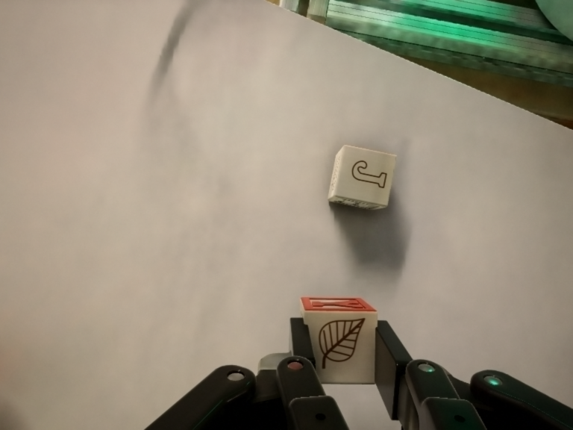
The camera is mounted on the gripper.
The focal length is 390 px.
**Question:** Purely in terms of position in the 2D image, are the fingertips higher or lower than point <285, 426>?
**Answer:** Higher.

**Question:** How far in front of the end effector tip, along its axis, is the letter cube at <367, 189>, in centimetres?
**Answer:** 5.5 cm.

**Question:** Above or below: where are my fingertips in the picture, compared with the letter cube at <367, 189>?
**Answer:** Below.

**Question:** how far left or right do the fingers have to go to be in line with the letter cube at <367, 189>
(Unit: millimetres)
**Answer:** 25 mm right.

